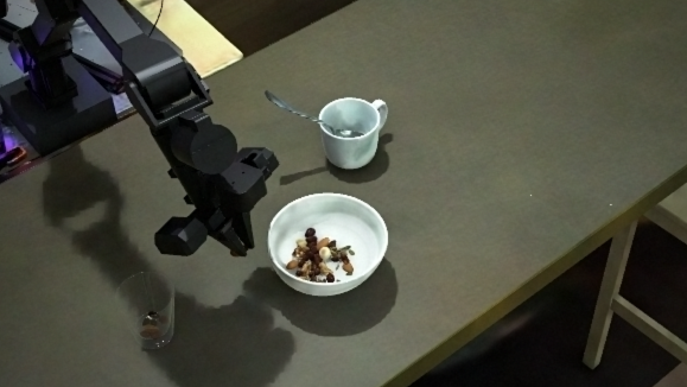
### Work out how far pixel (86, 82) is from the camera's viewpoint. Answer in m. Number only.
1.78

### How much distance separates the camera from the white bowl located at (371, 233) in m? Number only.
1.47

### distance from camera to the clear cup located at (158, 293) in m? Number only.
1.40

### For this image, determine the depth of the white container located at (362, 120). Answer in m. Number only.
1.64

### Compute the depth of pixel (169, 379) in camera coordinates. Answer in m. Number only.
1.37

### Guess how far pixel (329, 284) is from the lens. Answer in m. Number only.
1.37

